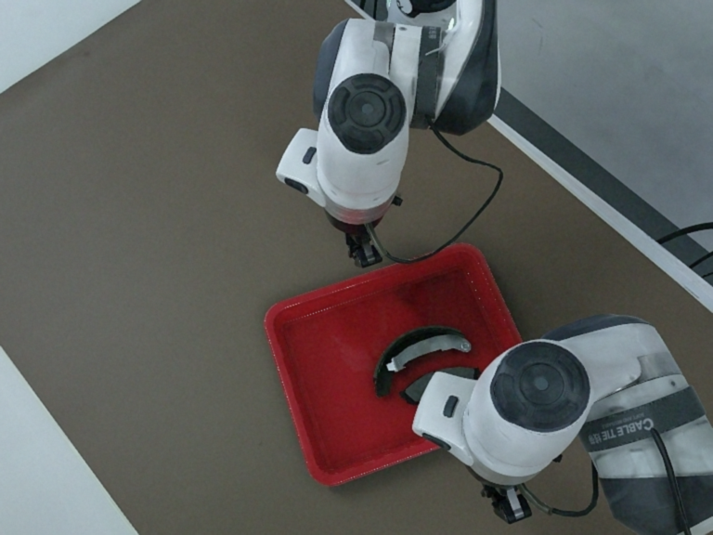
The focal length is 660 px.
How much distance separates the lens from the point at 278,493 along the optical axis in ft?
2.90

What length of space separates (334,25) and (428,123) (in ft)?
1.99

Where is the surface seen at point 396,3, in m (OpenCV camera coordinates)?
(0.074, -0.484, 1.213)

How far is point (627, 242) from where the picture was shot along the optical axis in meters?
1.00

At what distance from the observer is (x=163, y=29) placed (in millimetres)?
1168

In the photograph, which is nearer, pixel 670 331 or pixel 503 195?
pixel 670 331

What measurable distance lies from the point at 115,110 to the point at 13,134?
17.0 centimetres

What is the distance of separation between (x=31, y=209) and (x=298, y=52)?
20.04 inches

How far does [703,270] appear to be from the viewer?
5.864 ft

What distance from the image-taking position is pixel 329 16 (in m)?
1.17

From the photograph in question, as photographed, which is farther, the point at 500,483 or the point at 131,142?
the point at 131,142

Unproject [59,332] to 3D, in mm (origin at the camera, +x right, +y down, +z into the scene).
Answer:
(-434, 94, 967)

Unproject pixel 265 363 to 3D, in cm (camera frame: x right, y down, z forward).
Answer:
(-13.0, 13.8, 94.8)

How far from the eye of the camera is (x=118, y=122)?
43.21 inches

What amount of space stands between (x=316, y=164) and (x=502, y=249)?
0.41m

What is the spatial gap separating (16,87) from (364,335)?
2.421 ft

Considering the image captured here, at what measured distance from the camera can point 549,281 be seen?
3.236ft

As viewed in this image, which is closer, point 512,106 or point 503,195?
point 503,195

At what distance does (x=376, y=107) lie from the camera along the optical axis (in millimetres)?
573

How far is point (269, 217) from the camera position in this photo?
1.03 metres

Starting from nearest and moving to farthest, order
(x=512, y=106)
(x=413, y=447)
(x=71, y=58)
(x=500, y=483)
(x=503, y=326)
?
1. (x=500, y=483)
2. (x=413, y=447)
3. (x=503, y=326)
4. (x=71, y=58)
5. (x=512, y=106)

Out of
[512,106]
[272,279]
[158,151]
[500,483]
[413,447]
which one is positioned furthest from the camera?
[512,106]

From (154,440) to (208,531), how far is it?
143mm
